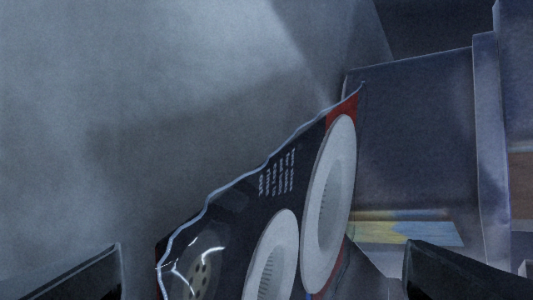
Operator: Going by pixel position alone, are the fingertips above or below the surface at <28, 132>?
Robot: below
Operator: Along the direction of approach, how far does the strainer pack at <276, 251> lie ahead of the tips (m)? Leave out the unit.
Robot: 0.082
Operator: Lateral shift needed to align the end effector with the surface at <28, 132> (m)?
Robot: left 0.070
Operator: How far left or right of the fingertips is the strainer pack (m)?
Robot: right 0.005
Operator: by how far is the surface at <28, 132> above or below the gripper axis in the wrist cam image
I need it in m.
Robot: up 0.029
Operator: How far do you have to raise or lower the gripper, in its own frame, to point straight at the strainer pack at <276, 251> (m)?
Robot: down 0.045
